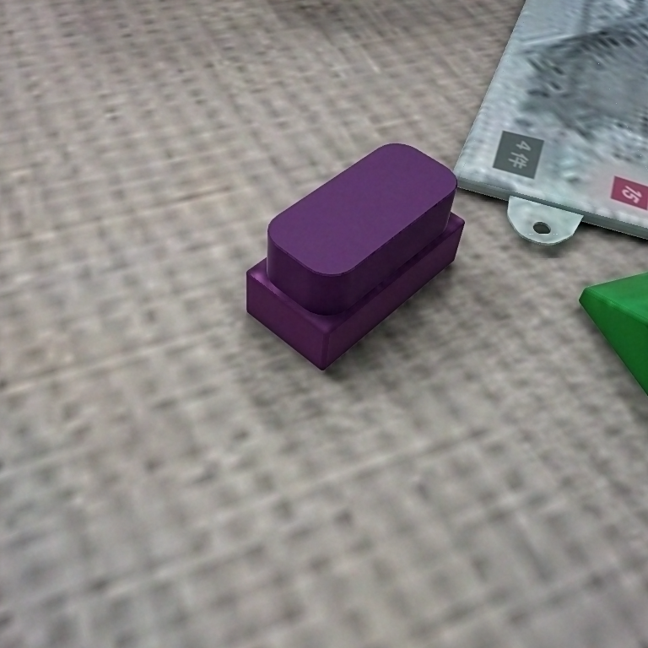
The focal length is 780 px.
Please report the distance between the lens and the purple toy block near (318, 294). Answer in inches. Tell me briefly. Close to 8.2 in.
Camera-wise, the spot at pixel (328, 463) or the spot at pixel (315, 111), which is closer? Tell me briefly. Should be the spot at pixel (328, 463).
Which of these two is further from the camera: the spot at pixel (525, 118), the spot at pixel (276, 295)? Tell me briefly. I'd go with the spot at pixel (525, 118).
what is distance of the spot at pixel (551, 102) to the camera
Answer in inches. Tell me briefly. It's roughly 12.0 in from the lens.
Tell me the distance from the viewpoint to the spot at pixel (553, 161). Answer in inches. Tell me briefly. The depth is 11.1 in.
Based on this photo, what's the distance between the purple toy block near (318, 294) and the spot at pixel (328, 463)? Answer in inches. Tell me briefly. 1.8 in or so.
